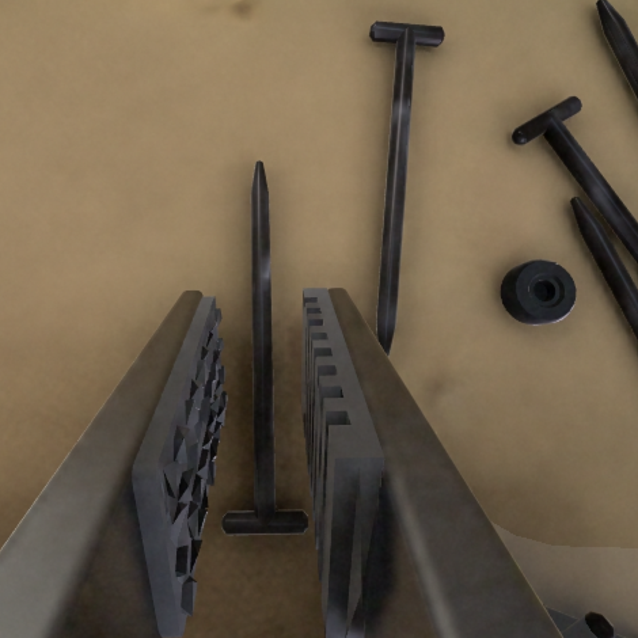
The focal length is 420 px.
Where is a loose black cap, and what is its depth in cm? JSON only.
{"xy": [538, 284], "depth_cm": 10.1}
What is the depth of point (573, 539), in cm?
9.6
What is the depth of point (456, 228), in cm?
10.6
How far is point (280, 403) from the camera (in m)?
0.101
